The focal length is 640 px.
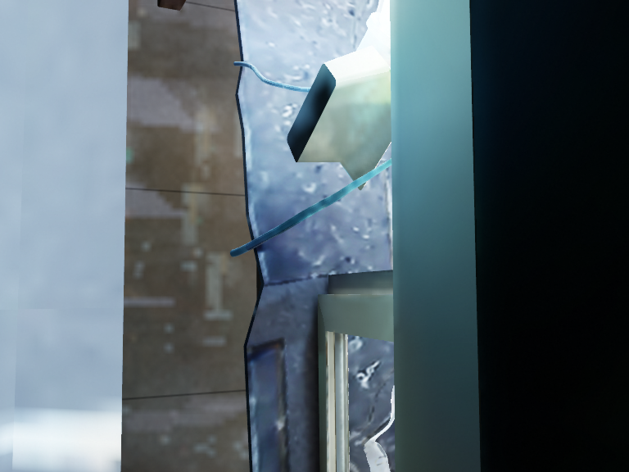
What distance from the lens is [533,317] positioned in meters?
0.287

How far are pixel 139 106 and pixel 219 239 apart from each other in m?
0.339

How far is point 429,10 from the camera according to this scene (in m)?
0.360

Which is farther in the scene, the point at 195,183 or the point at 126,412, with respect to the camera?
the point at 195,183

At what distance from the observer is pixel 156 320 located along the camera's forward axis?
1.366 m

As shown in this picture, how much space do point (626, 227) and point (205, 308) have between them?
1.231m

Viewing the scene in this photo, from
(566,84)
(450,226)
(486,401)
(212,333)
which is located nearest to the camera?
(566,84)

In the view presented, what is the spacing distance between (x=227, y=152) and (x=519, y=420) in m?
1.247

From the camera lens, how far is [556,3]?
0.282m

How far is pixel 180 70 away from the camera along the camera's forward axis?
1445 mm

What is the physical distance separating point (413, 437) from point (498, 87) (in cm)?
19.4

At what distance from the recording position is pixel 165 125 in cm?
141.8

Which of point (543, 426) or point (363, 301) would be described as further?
point (363, 301)

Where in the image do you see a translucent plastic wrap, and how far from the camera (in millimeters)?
(377,462), 684 millimeters

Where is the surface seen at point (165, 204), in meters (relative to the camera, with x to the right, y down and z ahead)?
(-0.326, -0.069, 1.400)

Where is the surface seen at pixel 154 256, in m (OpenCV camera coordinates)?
(-0.344, 0.043, 1.378)

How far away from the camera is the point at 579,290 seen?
0.872 ft

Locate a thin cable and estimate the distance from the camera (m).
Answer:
[282,85], 0.604 m

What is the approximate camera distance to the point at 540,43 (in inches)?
11.39
